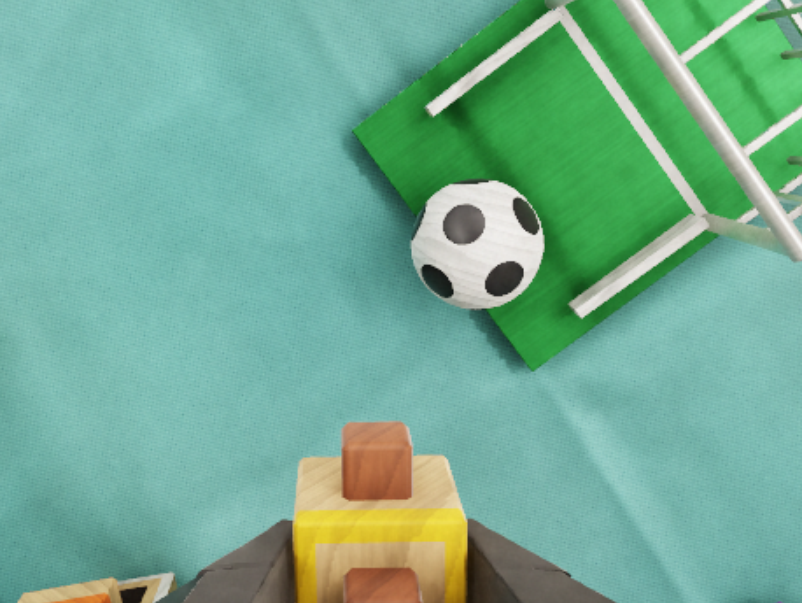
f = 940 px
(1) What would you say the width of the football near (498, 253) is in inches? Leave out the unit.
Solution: 1.7
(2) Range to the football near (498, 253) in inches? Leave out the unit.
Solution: 11.5
